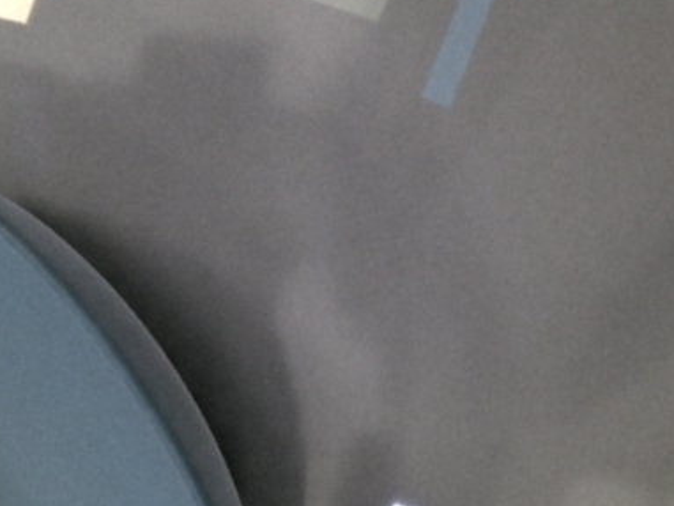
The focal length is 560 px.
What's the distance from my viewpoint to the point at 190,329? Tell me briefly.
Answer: 4.7 inches from the camera.
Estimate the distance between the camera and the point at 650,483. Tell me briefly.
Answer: 4.1 inches from the camera.
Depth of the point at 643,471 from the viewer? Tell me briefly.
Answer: Depth: 4.1 inches.
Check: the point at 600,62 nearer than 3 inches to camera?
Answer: No
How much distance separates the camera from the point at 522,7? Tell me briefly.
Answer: It's about 3.9 inches away.
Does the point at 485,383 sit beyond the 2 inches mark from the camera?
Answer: Yes
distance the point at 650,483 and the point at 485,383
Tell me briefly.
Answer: roughly 1.8 inches
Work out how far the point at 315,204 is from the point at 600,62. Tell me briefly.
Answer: About 2.5 inches.
